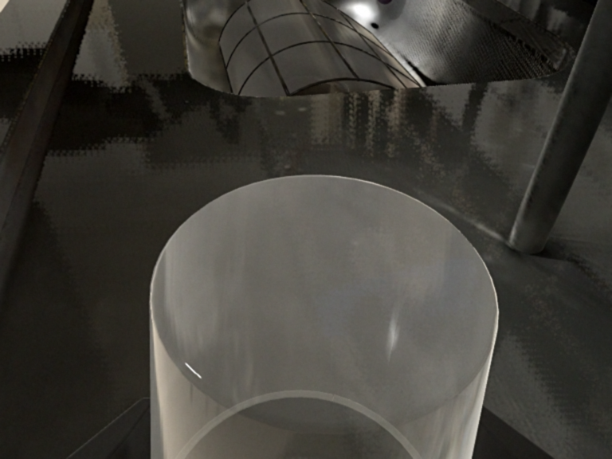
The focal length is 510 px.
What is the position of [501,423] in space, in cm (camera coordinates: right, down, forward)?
(3.5, 3.4, 8.9)

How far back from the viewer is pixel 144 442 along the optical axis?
3.83 inches

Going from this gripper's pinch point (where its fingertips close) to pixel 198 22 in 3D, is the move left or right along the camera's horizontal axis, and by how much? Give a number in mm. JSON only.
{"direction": "left", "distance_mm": 161}

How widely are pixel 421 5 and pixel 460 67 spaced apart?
143 mm

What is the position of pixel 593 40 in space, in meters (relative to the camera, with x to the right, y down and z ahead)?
(0.095, -0.063, 0.168)

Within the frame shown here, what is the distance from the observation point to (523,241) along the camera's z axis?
0.724ft

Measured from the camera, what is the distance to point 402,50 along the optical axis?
71.0 cm

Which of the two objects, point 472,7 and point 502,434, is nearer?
point 502,434

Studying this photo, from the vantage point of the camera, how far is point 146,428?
9.8 cm

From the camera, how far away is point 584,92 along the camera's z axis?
17.6 centimetres

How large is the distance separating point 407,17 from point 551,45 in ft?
1.048

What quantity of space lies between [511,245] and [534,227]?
1.5 cm

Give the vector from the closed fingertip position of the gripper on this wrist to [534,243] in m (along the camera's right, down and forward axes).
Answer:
(0.099, -0.034, 0.112)

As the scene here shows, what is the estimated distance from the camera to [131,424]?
91mm

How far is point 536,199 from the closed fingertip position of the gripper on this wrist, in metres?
0.148

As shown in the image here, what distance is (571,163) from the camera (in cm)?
19.3

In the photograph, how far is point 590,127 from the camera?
183 millimetres

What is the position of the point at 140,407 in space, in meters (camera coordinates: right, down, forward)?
(-0.032, 0.035, 0.099)

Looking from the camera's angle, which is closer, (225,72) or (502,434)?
(502,434)

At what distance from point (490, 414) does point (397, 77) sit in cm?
50.0

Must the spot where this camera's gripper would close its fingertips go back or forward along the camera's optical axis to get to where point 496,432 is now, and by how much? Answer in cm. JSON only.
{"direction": "back", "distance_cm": 2.2}

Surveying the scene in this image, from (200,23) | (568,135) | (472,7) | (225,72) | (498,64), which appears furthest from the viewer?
(200,23)

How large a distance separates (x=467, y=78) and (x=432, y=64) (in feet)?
0.260

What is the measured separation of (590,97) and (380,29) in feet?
2.158

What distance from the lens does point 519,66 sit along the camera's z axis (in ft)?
1.636

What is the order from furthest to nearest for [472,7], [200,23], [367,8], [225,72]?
[367,8] → [200,23] → [225,72] → [472,7]
